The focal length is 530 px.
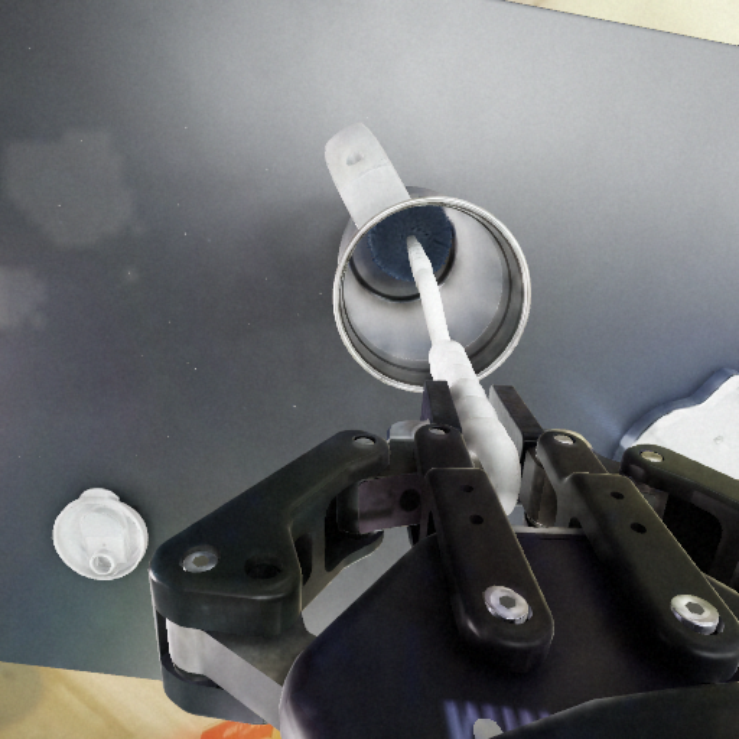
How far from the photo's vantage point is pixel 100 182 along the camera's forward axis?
42.5 centimetres

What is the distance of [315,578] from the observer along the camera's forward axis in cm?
10.8

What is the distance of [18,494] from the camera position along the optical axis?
20.22 inches

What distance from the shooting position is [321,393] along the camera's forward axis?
1.581ft

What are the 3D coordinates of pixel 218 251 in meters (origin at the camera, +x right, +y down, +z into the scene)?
(-0.125, -0.098, 0.442)

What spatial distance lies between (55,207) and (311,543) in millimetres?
439

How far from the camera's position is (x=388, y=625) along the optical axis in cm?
7.5

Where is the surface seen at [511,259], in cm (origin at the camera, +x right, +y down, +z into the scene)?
(6.1, -4.7, 22.7)

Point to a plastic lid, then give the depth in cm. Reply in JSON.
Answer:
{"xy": [116, 533], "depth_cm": 51.5}

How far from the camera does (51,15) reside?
0.388 meters

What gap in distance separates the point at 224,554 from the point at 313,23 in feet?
1.372

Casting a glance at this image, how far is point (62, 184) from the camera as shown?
0.425 meters

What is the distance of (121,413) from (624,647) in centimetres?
49.0

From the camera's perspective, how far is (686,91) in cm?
40.5

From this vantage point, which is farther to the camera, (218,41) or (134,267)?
(134,267)

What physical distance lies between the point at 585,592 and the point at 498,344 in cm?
16.4

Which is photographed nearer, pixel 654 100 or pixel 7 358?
pixel 654 100

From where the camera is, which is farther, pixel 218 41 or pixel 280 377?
pixel 280 377
